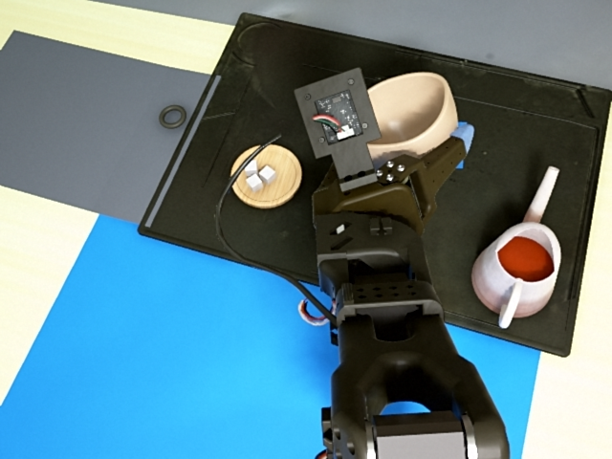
Operator: From the camera's point of view, is the grey sheet located at (104,139) more than 900 millimeters away?
Robot: no
Operator: From the camera's point of view, is the surface at (223,382) more than 330 millimeters away?
Robot: yes
Operator: From the camera's point of view, is the dark ring located at (170,108) more than 1000 millimeters away?
Robot: no
Operator: From the camera's point of view, is the surface at (179,70) more than 500 millimeters away?
Robot: yes
Operator: From the camera's point of view, is the surface at (510,308) more than 300 millimeters away?
Robot: yes
